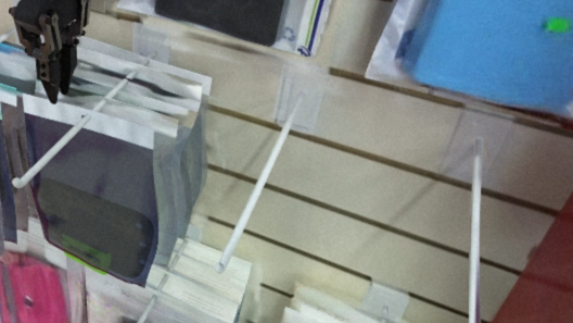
the white hook near (486,134) camera depth	65 cm
camera range to pixel (79,321)	98 cm
d(pixel (103,281), the white hook near (486,134))	53 cm
pixel (103,281) vs pixel (157,104) closest	pixel (157,104)
sensor-to-pixel (131,87) distance	63 cm
